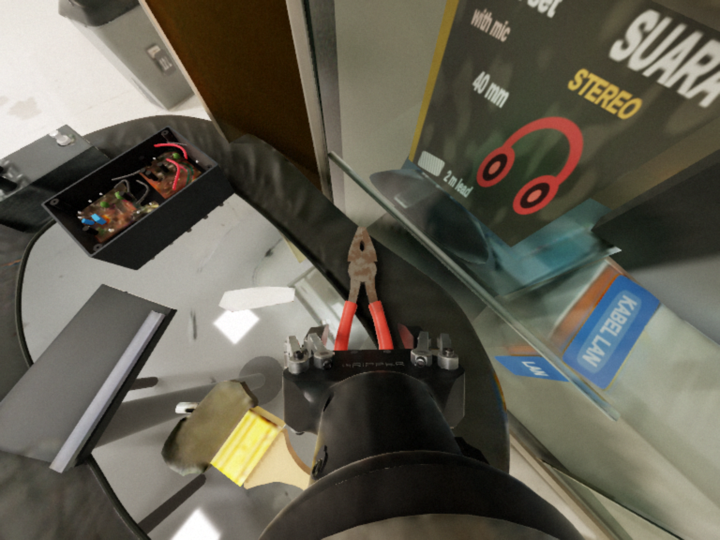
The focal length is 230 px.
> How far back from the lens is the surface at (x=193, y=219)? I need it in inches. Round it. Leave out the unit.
11
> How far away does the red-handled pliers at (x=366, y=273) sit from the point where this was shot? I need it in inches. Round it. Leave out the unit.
10
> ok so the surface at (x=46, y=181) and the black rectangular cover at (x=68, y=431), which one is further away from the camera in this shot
surface at (x=46, y=181)
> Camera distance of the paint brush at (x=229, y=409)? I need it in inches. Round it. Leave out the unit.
8
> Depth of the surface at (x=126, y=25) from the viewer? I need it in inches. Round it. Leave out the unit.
29
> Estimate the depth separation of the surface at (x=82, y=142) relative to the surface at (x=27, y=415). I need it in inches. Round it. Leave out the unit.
3
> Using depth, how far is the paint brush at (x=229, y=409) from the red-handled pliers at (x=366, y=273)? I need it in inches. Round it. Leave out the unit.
7
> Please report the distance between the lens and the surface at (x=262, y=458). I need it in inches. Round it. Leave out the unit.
7
